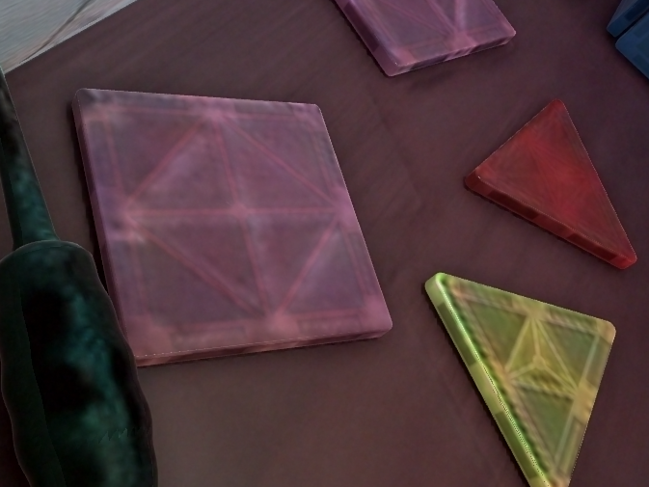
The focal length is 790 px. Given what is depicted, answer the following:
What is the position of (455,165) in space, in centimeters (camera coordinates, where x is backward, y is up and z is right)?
(-27.1, 2.7, 4.5)

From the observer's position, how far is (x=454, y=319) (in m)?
0.229

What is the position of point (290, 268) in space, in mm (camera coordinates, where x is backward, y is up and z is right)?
(-208, -7, -9)

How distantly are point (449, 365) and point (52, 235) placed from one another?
12.0 centimetres

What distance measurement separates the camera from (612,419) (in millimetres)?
249

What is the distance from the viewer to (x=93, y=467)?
134 mm

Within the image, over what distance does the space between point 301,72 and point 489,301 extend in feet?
0.307

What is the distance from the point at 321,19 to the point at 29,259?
0.159 metres

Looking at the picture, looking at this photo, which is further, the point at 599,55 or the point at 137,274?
the point at 599,55

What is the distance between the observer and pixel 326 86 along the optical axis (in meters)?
0.259

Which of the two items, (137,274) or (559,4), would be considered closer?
(137,274)

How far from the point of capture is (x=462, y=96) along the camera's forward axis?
29.1 centimetres

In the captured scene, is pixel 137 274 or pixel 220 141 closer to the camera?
pixel 137 274

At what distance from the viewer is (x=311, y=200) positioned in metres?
0.223

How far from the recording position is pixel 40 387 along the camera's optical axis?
0.453ft

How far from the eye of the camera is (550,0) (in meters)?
0.357

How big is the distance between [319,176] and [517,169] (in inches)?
3.26
